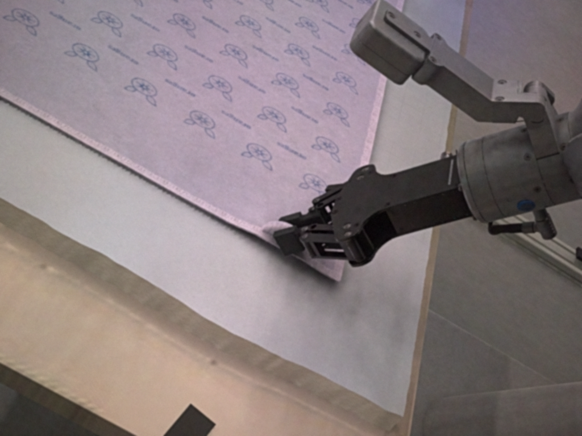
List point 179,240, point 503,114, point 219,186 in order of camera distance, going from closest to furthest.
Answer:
point 503,114 < point 179,240 < point 219,186

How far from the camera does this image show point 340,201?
729 mm

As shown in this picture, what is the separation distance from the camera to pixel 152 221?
71.3cm

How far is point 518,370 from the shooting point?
1441 millimetres

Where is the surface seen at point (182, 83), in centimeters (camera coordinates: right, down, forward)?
(-8.8, -11.0, 83.8)

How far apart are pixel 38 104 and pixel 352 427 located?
0.32 meters

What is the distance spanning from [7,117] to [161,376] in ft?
0.70

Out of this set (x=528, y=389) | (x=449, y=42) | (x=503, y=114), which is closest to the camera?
(x=503, y=114)

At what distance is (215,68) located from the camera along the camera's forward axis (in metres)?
0.88

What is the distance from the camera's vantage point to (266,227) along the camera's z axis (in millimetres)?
747

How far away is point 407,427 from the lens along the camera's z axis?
73.0 centimetres

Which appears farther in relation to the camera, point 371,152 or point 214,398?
point 371,152

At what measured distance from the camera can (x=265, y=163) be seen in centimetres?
81.8

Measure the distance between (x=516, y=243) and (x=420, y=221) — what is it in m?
1.58

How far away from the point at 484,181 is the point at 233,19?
37.2cm

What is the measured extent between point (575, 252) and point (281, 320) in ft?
5.53

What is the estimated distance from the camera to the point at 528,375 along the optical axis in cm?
144.6

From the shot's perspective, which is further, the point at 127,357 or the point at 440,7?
the point at 440,7

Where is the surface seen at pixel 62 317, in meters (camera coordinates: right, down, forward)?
(-0.142, 0.062, 0.642)

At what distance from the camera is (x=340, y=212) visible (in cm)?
71.7

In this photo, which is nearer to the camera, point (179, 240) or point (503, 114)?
point (503, 114)

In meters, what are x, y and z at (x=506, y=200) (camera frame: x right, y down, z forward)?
(0.139, -0.011, 0.662)

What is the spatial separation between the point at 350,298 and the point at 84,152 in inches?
8.71
